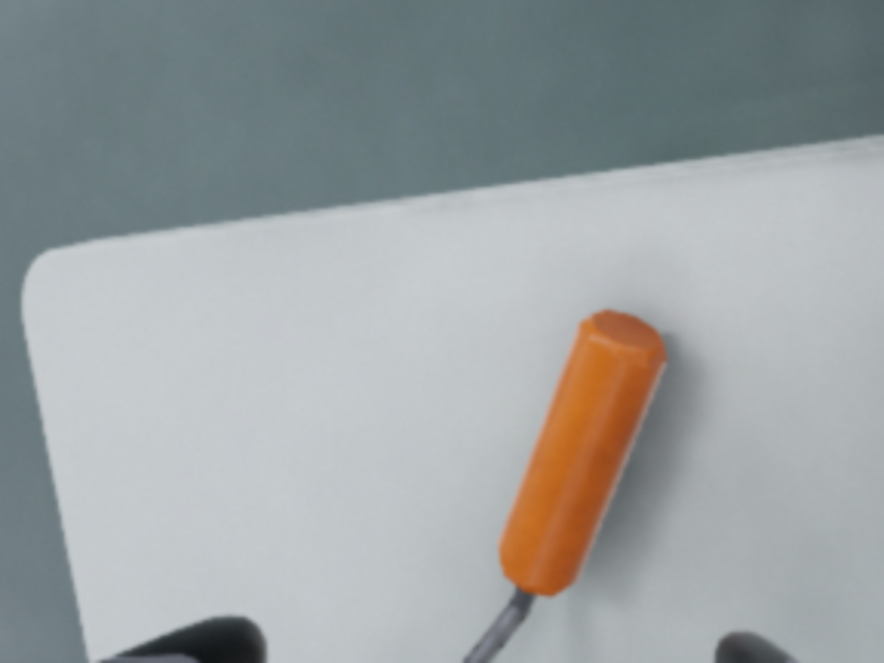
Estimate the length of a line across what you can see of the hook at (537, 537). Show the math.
Physical size ≈ 2.4 cm
Opposite edges: (503, 524), (588, 558)
Size in the image = √((588 − 503)² + (558 − 524)²) = 92 px
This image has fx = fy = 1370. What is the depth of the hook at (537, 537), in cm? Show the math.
Depth = focal length × physical size / size in the image = 1370 × 2.4 / 92 = 35.7 cm
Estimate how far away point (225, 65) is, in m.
1.739
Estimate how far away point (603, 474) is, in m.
0.348
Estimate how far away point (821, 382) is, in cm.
32.4
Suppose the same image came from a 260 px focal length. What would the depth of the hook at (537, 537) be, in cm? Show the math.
Depth = focal length × physical size / size in the image = 260 × 2.4 / 92 = 6.8 cm
